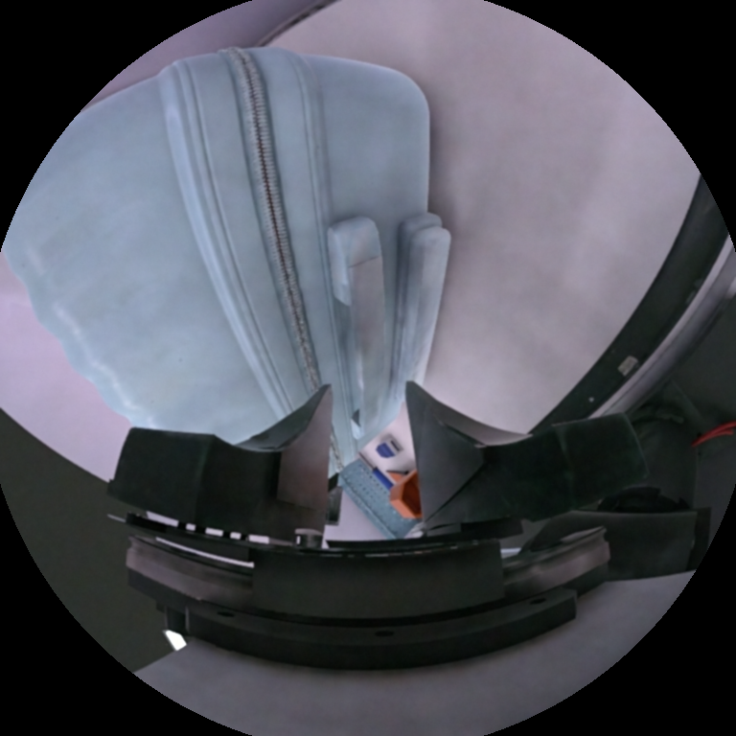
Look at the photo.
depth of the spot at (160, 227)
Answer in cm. 6.5 cm.
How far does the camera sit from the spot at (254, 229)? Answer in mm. 88 mm.
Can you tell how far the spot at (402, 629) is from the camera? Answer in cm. 2.1 cm.
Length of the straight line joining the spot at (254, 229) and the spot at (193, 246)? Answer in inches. 1.0 in.
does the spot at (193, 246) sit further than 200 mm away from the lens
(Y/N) N.
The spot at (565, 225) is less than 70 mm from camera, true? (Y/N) N.
